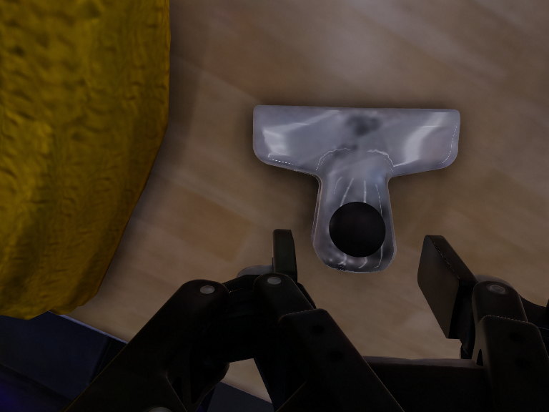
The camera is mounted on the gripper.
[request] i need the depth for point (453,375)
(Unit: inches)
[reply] 4in
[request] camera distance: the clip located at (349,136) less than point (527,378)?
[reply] no
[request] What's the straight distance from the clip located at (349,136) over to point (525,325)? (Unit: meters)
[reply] 0.10m
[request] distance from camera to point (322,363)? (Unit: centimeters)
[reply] 8cm
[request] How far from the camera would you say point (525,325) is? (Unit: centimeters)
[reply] 10cm
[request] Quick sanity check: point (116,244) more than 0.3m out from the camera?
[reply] no
